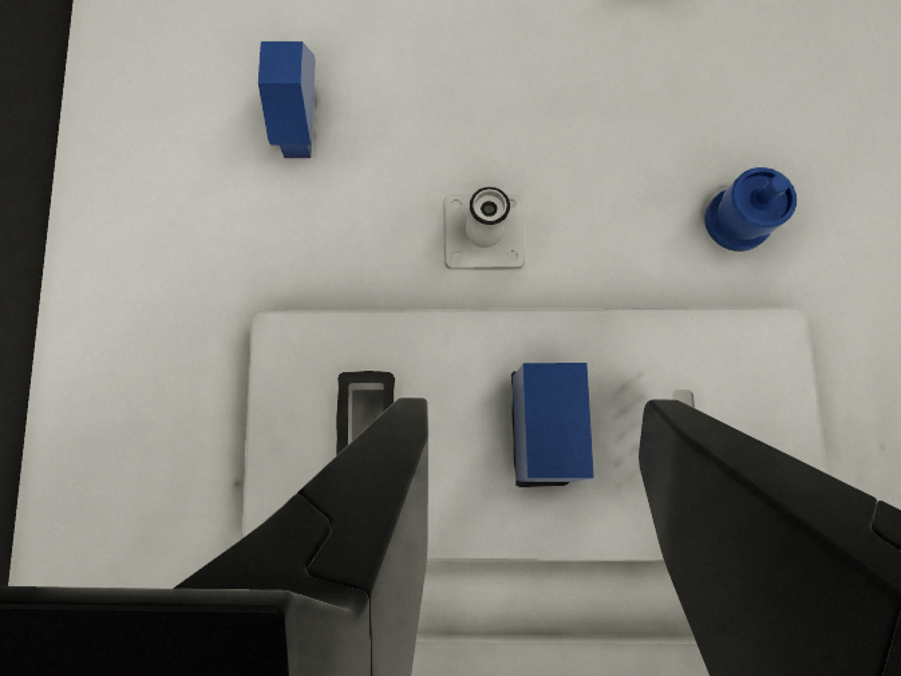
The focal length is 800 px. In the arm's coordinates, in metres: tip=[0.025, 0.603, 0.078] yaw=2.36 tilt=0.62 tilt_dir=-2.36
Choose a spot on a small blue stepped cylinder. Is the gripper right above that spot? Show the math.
Small blue stepped cylinder: at (738, 229)
Where the gripper would land: (498, 456)
Error right in the image ~ 0.052 m
Error up in the image ~ 0.049 m
Image right, in the arm's axes = (cos(yaw), sin(yaw)) = (cos(2.36), sin(2.36)) = (-0.710, 0.704)
Image up, in the arm's axes = (-sin(yaw), cos(yaw)) = (-0.704, -0.710)
Move = error right * image right + error up * image up = 0.052 * (-0.710, 0.704) + 0.049 * (-0.704, -0.710) = (-0.071, 0.002) m
Goal = tip + move = (0.025, 0.603) + (-0.071, 0.002) = (-0.046, 0.605) m
Length of the move = sqrt((-0.071)**2 + 0.002**2) = 0.071 m
Lined up (within 0.02 m)? 0.071 >= 0.02, so no
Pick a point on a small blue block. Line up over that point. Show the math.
Small blue block: at (288, 59)
Where the gripper would land: (498, 456)
Error right in the image ~ -0.043 m
Error up in the image ~ 0.080 m
Image right, in the arm's axes = (cos(yaw), sin(yaw)) = (cos(2.36), sin(2.36)) = (-0.710, 0.704)
Image up, in the arm's axes = (-sin(yaw), cos(yaw)) = (-0.704, -0.710)
Move = error right * image right + error up * image up = -0.043 * (-0.710, 0.704) + 0.080 * (-0.704, -0.710) = (-0.026, -0.087) m
Goal = tip + move = (0.025, 0.603) + (-0.026, -0.087) = (-0.001, 0.516) m
Length of the move = sqrt((-0.026)**2 + (-0.087)**2) = 0.091 m
Lined up before moving (within 0.02 m)? 0.091 >= 0.02, so no
